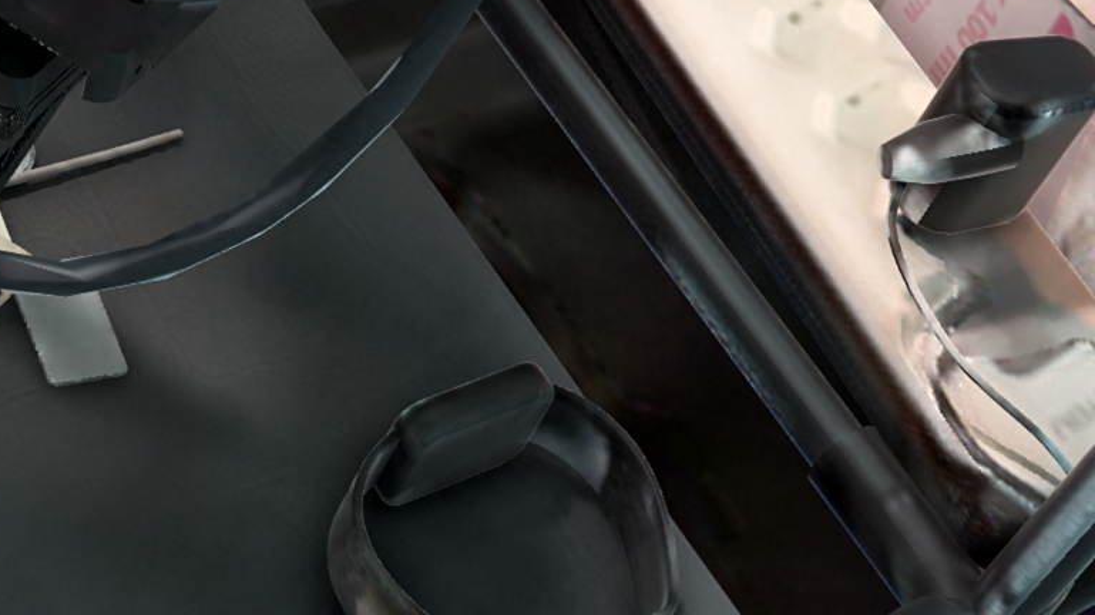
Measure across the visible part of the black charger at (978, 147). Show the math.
Actual size ≈ 5.9 cm
Edge pixels: (914, 222), (1073, 38)
Size in pixels = √((1073 - 914)² + (222 - 38)²) = 243 px
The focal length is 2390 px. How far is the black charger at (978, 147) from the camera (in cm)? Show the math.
Depth = focal length × actual size / size in pixels = 2390 × 5.9 / 243 = 58.0 cm
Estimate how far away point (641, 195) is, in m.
0.621
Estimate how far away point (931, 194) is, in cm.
58.1
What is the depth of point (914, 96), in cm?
62.2
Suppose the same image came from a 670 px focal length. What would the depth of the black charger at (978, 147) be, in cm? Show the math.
Depth = focal length × actual size / size in pixels = 670 × 5.9 / 243 = 16.3 cm
